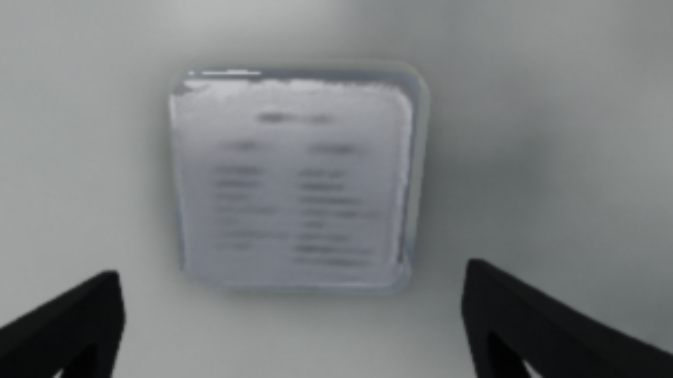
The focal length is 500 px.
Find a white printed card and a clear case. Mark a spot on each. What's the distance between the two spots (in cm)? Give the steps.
White printed card: at (271, 174), depth ≈ 14.0 cm
Clear case: at (419, 93), depth ≈ 13.4 cm
Gap across the image ≈ 4.6 cm
Depth gap = 14.0 - 13.4 = 0.6 cm
Total distance = √(gap across the image² + depth gap²) = √(4.6² + 0.6²) = 4.6 cm
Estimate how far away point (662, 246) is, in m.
0.17
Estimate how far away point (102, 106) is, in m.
0.16
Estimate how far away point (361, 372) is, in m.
0.19
